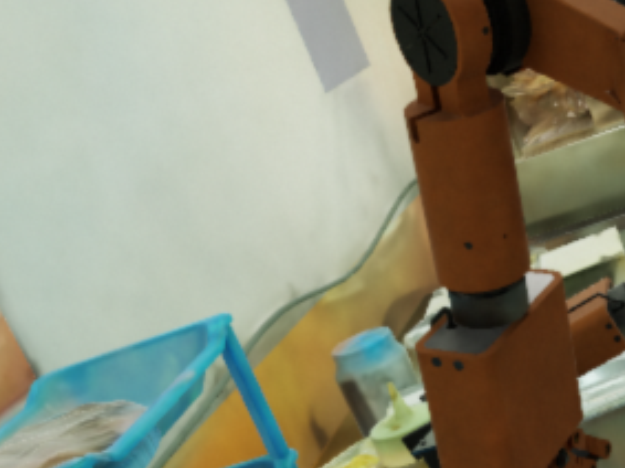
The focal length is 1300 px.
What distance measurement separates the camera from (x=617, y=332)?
934 mm

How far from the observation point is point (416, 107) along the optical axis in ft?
1.829

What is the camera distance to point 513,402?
1.879ft

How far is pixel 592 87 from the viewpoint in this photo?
1.669 ft

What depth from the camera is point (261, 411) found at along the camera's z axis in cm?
114.0

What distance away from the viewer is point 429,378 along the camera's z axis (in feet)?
1.881

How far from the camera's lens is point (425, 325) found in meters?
1.780

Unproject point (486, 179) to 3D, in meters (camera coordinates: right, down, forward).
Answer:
(0.073, -0.023, 0.544)

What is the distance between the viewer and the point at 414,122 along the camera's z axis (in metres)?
0.548

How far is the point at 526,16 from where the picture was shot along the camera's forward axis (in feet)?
1.726

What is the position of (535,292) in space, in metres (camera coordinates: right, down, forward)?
(0.103, 0.027, 0.597)
